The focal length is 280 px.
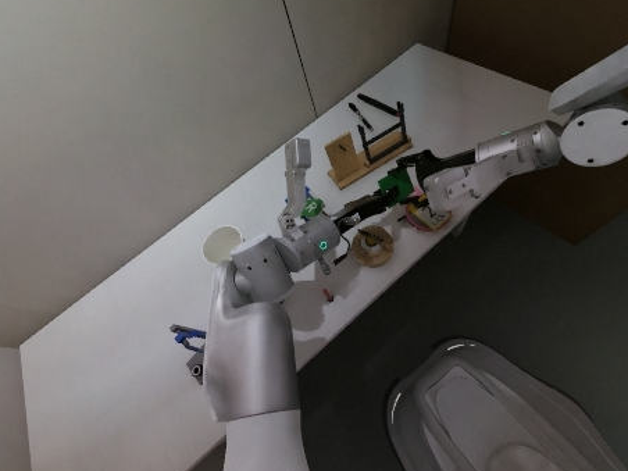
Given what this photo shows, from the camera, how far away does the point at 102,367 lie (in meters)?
0.636

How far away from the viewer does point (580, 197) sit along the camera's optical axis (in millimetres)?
998

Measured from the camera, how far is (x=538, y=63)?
0.790 meters

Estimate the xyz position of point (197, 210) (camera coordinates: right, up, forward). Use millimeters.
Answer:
(-322, 73, 775)

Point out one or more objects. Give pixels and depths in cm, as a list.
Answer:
- stand [361, 164]: 69.6 cm

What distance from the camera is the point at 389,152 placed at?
26.88 inches

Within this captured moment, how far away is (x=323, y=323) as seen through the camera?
1.844 feet

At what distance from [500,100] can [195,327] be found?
0.930 metres

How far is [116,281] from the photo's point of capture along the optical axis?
2.408 ft

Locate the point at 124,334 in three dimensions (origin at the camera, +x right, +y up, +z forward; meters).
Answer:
(-0.438, -0.225, 0.660)

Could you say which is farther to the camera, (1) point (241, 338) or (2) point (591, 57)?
(2) point (591, 57)

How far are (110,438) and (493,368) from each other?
110.2 centimetres

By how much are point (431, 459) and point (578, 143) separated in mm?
1029

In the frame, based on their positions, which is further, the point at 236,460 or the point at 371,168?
the point at 371,168

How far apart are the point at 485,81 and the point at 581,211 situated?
2.318 feet

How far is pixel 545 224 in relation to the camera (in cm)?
121.3

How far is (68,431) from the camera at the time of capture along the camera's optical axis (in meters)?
0.592

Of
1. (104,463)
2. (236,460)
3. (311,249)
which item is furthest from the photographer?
(104,463)
